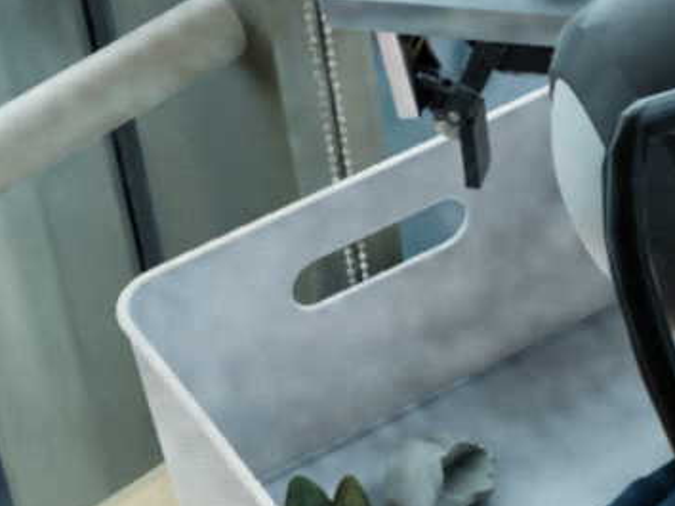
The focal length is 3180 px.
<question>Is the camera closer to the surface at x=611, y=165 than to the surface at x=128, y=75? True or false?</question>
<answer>true</answer>
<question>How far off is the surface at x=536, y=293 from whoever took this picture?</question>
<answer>5.4 feet</answer>
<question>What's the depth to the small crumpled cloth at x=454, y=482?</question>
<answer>5.2 feet</answer>
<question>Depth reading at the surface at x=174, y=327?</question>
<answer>5.0 feet</answer>
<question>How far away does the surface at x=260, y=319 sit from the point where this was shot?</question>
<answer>5.1 feet</answer>
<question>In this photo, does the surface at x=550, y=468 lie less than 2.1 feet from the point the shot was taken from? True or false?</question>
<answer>false</answer>
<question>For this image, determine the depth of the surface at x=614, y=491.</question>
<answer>5.2 feet</answer>
